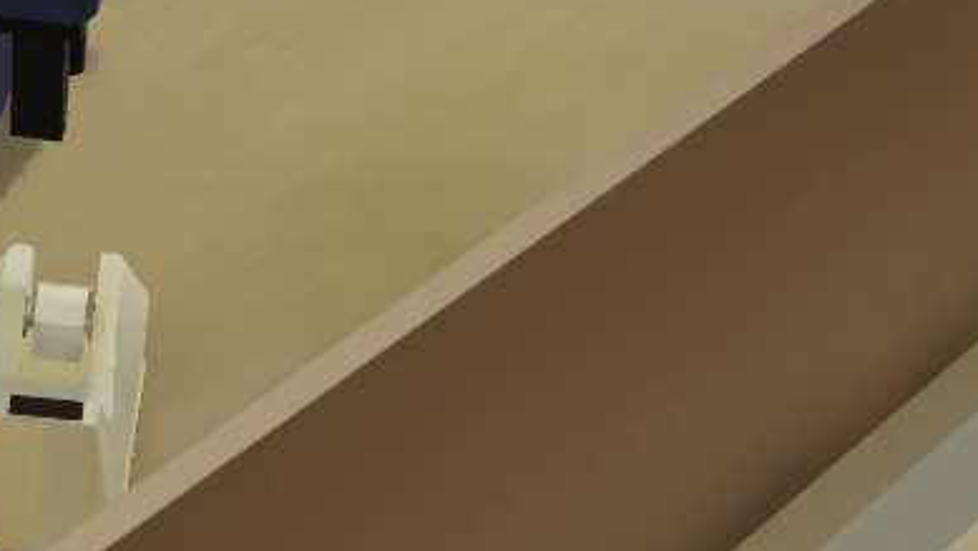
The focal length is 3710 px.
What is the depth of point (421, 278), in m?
1.333
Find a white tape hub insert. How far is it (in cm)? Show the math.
Location: (54, 308)
Opposite edges: (55, 359), (62, 287)
Size in the image = √((62 - 55)² + (359 - 287)²) = 72 px
Physical size ≈ 2.4 cm
Distance from the camera = focal length · physical size / size in the image = 3710 · 2.4 / 72 = 123.7 cm
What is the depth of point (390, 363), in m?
0.796
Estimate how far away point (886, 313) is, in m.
1.025
